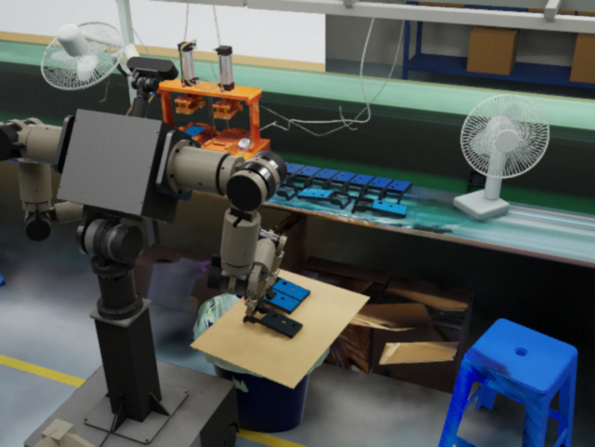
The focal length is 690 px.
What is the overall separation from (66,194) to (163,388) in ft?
2.596

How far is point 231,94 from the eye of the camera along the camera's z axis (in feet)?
8.897

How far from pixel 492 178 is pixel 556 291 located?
1.119 metres

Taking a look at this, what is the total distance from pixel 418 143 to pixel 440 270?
2.429 ft

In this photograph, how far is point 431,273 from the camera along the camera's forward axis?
3538 mm

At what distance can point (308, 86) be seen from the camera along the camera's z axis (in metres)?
3.982

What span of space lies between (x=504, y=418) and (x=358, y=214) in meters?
0.961

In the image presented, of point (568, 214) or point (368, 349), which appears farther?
point (368, 349)

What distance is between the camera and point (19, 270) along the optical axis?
11.896ft

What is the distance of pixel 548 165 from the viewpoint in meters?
2.942

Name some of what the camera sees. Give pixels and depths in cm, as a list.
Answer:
- tan flat rectangular sheet (316,318): 244.4 cm
- white fan (495,206): 252.7 cm
- blue plastic stool (522,379): 214.5 cm

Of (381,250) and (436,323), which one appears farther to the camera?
(381,250)

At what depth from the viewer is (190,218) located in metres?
4.111

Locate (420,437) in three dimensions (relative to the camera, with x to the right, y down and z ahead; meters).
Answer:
(0.457, 0.791, 2.555)

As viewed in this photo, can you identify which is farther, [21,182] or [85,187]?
[21,182]

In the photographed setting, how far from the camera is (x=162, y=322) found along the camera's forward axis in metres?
3.204

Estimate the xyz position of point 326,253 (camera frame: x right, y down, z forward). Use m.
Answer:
(0.158, 0.163, 3.726)

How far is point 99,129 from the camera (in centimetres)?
194.0
